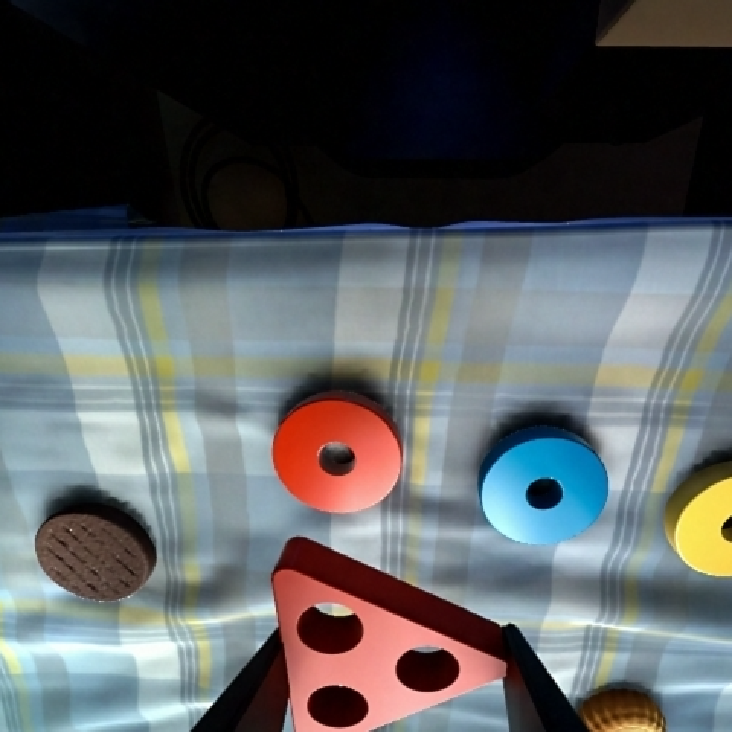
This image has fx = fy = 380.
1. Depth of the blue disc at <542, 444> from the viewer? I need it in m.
0.129 m
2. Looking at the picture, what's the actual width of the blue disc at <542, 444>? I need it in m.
0.045 m
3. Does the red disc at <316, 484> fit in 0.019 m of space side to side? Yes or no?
no
